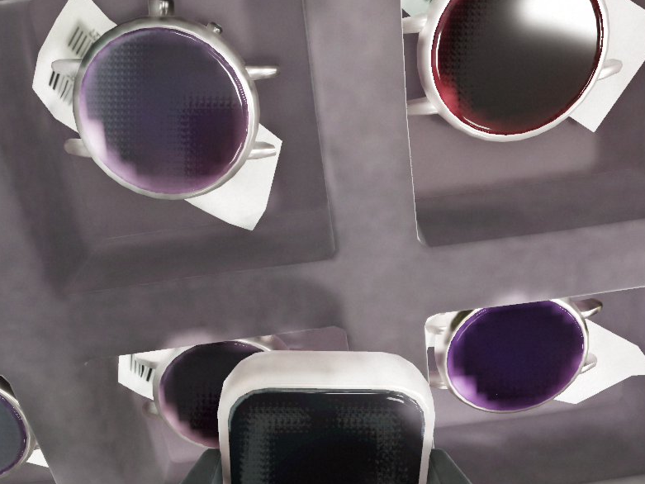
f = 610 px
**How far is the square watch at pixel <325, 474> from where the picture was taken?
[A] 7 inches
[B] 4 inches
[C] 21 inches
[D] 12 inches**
B

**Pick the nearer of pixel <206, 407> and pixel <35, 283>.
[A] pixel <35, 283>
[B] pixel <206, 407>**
A

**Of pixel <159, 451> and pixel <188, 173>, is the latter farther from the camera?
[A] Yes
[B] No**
B

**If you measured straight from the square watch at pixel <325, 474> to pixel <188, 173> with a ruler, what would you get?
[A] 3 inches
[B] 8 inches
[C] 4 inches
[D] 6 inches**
A

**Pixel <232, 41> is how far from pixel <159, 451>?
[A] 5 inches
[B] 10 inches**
A

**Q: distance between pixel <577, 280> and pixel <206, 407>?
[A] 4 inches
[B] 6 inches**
A

